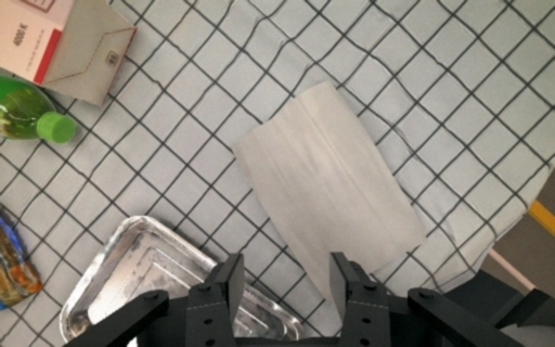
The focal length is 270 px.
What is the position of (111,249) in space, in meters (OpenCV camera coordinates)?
(-0.191, 0.088, 0.307)

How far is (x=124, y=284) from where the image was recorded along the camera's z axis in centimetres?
32.6

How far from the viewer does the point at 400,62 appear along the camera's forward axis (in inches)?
11.86

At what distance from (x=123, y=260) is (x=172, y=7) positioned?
305mm

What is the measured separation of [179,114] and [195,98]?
1.07 inches

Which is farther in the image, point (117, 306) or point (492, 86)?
point (117, 306)

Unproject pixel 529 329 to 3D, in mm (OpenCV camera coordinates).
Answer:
(274, 169, 291)

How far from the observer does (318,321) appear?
1.054 ft

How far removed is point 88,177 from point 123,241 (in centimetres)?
9.0

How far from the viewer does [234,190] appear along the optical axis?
0.316 metres

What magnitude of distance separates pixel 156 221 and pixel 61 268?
147 mm

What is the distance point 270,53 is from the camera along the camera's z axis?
306 mm

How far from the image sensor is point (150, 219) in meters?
0.303

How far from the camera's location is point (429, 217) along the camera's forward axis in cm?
30.9

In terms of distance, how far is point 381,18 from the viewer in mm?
300

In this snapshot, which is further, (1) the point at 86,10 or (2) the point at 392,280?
(2) the point at 392,280

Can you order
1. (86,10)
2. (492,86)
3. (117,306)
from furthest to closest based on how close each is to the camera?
1. (117,306)
2. (492,86)
3. (86,10)

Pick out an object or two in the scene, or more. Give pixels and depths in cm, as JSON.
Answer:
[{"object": "white sheet", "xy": [375, 222], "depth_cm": 31.1}]
